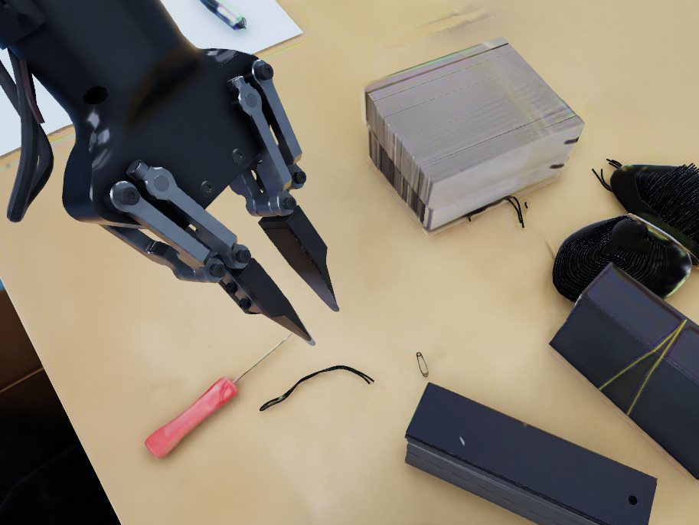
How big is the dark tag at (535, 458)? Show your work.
Real size ≈ 12.7 cm
Edges: (416, 407), (651, 509)
Size in pixels = √((651 - 416)² + (509 - 407)²) = 256 px
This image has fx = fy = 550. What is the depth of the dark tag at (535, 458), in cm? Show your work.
Distance from the camera = focal length · real size / size in pixels = 550 · 12.7 / 256 = 27.3 cm
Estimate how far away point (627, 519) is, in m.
0.271
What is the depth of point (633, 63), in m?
0.542
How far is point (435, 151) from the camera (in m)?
0.389
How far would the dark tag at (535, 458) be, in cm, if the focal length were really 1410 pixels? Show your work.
Distance from the camera = focal length · real size / size in pixels = 1410 · 12.7 / 256 = 69.9 cm
